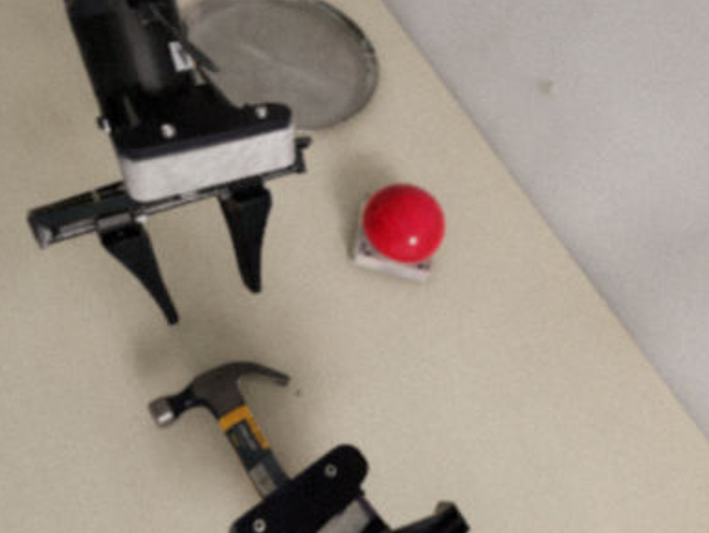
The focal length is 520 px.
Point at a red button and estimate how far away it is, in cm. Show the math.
Position in the image: (412, 225)
Edges: (389, 273), (412, 184)
Span in the image = √((412 - 389)² + (273 - 184)²) = 92 px
Real span ≈ 9.8 cm
Depth = focal length × real span / span in the image = 520 × 9.8 / 92 = 55.4 cm
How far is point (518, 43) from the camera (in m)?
0.591
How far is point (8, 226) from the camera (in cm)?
49.1
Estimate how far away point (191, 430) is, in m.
0.445
